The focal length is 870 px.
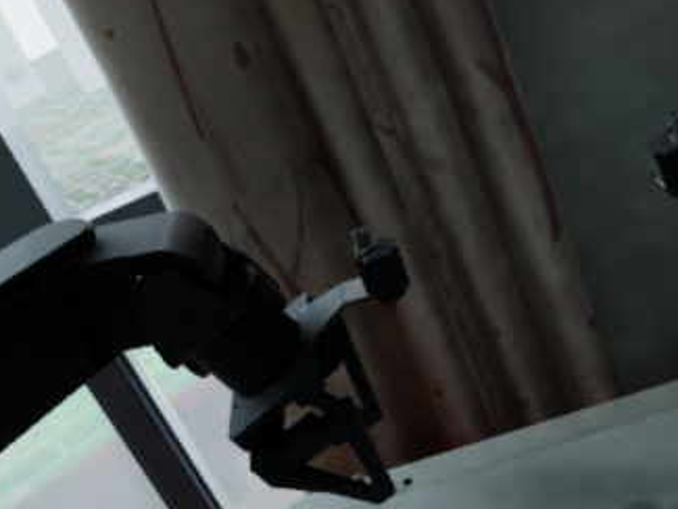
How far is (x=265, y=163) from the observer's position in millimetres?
757

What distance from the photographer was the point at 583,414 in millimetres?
623

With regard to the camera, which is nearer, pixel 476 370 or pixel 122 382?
pixel 476 370

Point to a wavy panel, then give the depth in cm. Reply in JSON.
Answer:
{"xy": [574, 507], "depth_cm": 52.3}

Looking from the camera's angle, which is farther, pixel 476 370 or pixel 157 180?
pixel 476 370

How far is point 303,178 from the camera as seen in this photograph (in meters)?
0.778

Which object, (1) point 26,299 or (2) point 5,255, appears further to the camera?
(2) point 5,255

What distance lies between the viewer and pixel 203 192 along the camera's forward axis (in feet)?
2.498

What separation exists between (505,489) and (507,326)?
32.6 centimetres

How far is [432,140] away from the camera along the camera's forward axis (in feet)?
2.591

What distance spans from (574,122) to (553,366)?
25.7 centimetres

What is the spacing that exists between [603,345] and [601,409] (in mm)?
283

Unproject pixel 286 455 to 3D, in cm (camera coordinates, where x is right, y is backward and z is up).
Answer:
(-2.9, -47.6, -11.2)

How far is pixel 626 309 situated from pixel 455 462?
396mm

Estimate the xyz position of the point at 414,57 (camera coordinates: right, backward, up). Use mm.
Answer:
(63, -758, 168)

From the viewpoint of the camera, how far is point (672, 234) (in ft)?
2.995

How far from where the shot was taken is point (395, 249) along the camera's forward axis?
0.486m

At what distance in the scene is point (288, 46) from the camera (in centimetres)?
77.4
